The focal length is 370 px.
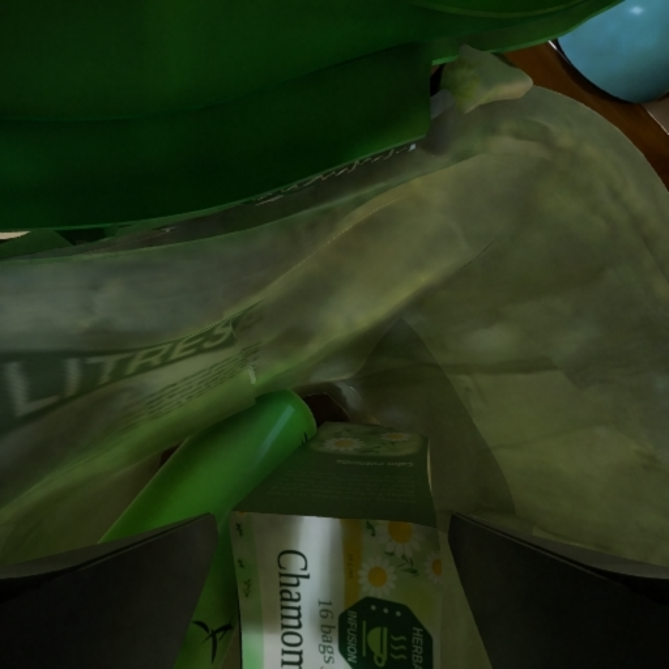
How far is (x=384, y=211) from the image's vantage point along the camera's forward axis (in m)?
0.09

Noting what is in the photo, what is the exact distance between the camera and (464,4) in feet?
0.23

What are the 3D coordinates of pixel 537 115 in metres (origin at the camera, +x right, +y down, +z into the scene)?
(0.048, -0.052, 0.088)

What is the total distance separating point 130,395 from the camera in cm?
9.4

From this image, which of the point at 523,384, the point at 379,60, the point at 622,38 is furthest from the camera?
the point at 622,38

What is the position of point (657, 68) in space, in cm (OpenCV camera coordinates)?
(17.5, -14.4, 20.0)

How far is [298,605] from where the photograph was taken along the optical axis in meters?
0.12

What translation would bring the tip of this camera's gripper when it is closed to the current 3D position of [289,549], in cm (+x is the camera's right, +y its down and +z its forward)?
(-1.4, 1.0, 0.4)

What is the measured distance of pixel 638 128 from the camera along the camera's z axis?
0.22m

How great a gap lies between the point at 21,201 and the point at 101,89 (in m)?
0.02

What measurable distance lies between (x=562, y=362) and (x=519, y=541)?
7.8 centimetres

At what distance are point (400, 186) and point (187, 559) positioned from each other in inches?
4.17

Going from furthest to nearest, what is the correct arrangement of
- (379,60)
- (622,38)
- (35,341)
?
(622,38) → (379,60) → (35,341)

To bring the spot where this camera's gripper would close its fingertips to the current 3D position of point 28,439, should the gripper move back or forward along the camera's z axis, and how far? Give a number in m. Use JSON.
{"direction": "back", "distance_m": 0.041}

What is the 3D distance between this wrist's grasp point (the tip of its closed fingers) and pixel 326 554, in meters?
0.01

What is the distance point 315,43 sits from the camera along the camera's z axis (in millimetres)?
71

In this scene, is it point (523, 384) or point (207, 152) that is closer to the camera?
point (207, 152)

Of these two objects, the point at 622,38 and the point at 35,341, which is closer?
the point at 35,341

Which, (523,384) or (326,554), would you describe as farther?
(523,384)

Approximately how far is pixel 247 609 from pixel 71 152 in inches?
5.44

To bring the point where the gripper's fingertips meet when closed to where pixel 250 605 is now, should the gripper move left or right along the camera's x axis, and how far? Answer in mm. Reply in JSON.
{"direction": "left", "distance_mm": 28}

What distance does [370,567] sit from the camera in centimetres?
11.5

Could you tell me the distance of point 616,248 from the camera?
0.322 ft

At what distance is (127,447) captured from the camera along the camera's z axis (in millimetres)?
129

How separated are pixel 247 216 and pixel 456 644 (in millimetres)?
192

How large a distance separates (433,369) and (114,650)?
16.0 cm

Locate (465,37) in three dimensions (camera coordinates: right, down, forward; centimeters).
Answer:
(3.0, -6.8, 8.4)
